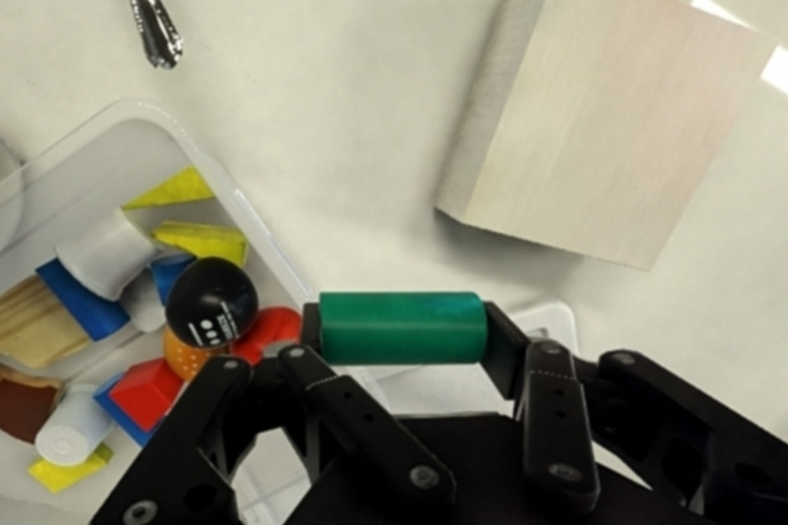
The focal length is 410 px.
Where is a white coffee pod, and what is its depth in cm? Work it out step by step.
Pixel: (89, 257)
Opposite edges: (77, 281), (140, 218)
Size in pixels = √((140 − 77)² + (281 − 218)²) = 89 px
Actual size ≈ 6.0 cm
Depth = focal length × actual size / size in pixels = 410 × 6.0 / 89 = 27.6 cm
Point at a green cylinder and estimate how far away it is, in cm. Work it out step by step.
Pixel: (397, 336)
Opposite edges: (403, 292), (403, 365)
Size in pixels = 365 − 292 = 73 px
Actual size ≈ 2.8 cm
Depth = focal length × actual size / size in pixels = 410 × 2.8 / 73 = 15.7 cm
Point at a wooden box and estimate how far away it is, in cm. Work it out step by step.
Pixel: (627, 152)
Opposite edges: (477, 75), (709, 165)
Size in pixels = √((709 − 477)² + (165 − 75)²) = 249 px
Actual size ≈ 14.3 cm
Depth = focal length × actual size / size in pixels = 410 × 14.3 / 249 = 23.5 cm
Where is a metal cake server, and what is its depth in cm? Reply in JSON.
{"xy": [152, 12], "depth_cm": 19.4}
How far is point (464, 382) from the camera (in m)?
0.354
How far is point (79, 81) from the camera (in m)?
0.259
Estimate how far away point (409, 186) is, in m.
0.297
